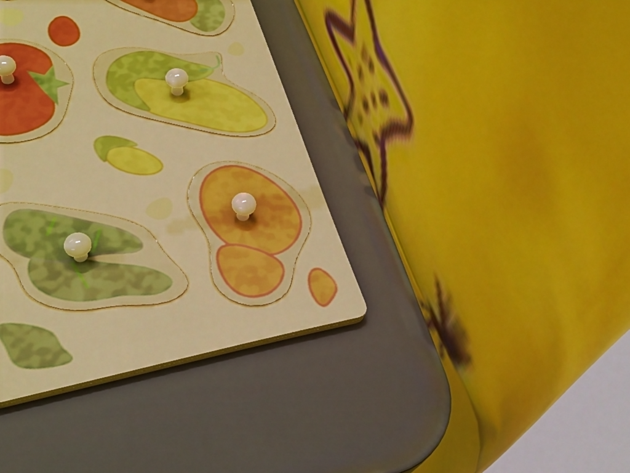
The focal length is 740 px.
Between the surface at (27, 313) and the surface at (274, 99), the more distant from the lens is the surface at (274, 99).
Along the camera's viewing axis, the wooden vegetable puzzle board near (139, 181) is 31.3 cm out.
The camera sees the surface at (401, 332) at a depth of 30.1 cm.
